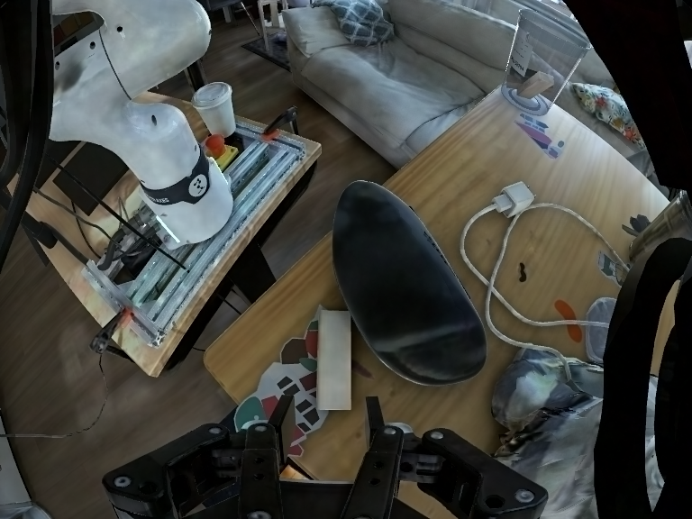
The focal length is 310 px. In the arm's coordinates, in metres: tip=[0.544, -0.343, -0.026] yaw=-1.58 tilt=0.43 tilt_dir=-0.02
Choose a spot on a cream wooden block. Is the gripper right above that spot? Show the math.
Cream wooden block: pixel (335, 384)
Where the gripper would land: (333, 409)
Gap right in the picture ≈ 0.001 m
Gap up in the picture ≈ 0.018 m
Picture right, in the arm's axes = (cos(yaw), sin(yaw)) = (cos(-1.58), sin(-1.58)) = (-0.009, -1.000)
Picture up, in the arm's axes = (-sin(yaw), cos(yaw)) = (1.000, -0.009)
Move = gap right × picture right + gap up × picture up = 0.001 × (-0.009, -1.000) + 0.018 × (1.000, -0.009) = (0.018, -0.001) m
Target = tip + move = (0.544, -0.343) + (0.018, -0.001) = (0.562, -0.344) m
Length of the move = √(0.018² + (-0.001)²) = 0.018 m
Lined up (within 0.02 m)? 0.018 < 0.02, so yes
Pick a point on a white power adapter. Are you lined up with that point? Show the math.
White power adapter: pixel (519, 198)
Where the gripper would land: (333, 409)
Gap right in the picture ≈ 0.181 m
Gap up in the picture ≈ 0.181 m
Picture right, in the arm's axes = (cos(yaw), sin(yaw)) = (cos(-1.58), sin(-1.58)) = (-0.009, -1.000)
Picture up, in the arm's axes = (-sin(yaw), cos(yaw)) = (1.000, -0.009)
Move = gap right × picture right + gap up × picture up = 0.181 × (-0.009, -1.000) + 0.181 × (1.000, -0.009) = (0.179, -0.183) m
Target = tip + move = (0.544, -0.343) + (0.179, -0.183) = (0.723, -0.526) m
Length of the move = √(0.179² + (-0.183)²) = 0.256 m
Lined up (within 0.02 m)? 0.256 ≥ 0.02, so no
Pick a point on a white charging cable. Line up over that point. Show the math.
White charging cable: pixel (497, 203)
Where the gripper would land: (333, 409)
Gap right in the picture ≈ 0.156 m
Gap up in the picture ≈ 0.176 m
Picture right, in the arm's axes = (cos(yaw), sin(yaw)) = (cos(-1.58), sin(-1.58)) = (-0.009, -1.000)
Picture up, in the arm's axes = (-sin(yaw), cos(yaw)) = (1.000, -0.009)
Move = gap right × picture right + gap up × picture up = 0.156 × (-0.009, -1.000) + 0.176 × (1.000, -0.009) = (0.175, -0.158) m
Target = tip + move = (0.544, -0.343) + (0.175, -0.158) = (0.719, -0.501) m
Length of the move = √(0.175² + (-0.158)²) = 0.236 m
Lined up before the move (within 0.02 m)? 0.236 ≥ 0.02, so no
